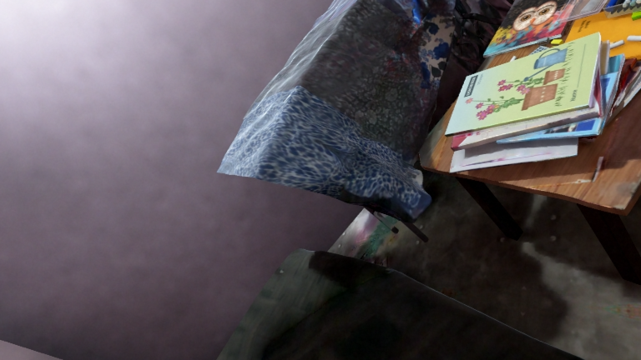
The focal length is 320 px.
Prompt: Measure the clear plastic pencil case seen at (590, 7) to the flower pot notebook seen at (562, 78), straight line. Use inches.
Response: approx. 11.2 inches

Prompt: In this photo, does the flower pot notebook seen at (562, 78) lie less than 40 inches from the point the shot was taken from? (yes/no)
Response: yes

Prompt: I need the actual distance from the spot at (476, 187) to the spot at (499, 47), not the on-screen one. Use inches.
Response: approx. 15.0 inches

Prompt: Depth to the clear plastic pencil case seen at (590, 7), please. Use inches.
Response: approx. 27.0 inches

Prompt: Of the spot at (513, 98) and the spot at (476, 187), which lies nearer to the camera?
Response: the spot at (513, 98)

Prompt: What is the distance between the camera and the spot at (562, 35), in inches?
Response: approx. 29.1 inches

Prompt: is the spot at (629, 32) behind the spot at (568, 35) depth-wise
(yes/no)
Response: no

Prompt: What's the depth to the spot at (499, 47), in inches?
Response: approx. 34.2 inches

